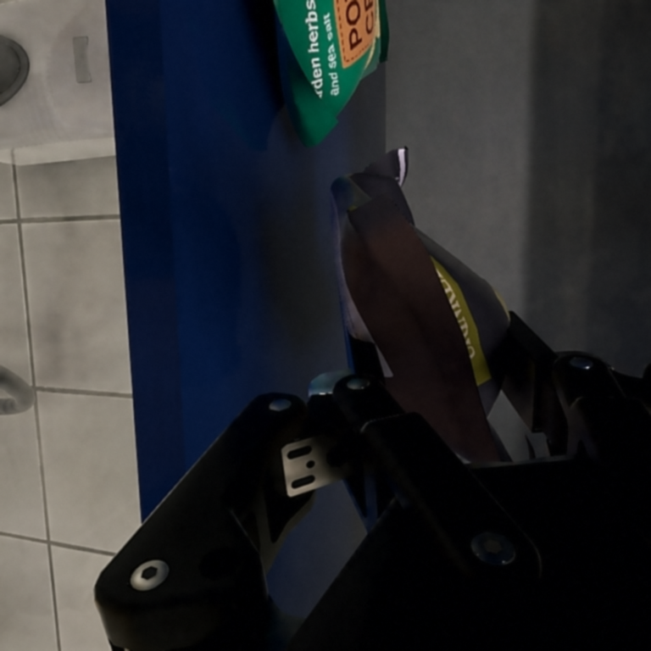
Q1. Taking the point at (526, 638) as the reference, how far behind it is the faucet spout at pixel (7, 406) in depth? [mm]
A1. 485 mm

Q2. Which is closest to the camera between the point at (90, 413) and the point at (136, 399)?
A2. the point at (136, 399)

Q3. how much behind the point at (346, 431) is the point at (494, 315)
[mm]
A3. 26 mm

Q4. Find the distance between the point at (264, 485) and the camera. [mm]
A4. 122 mm

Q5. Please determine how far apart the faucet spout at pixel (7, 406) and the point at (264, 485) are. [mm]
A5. 533 mm

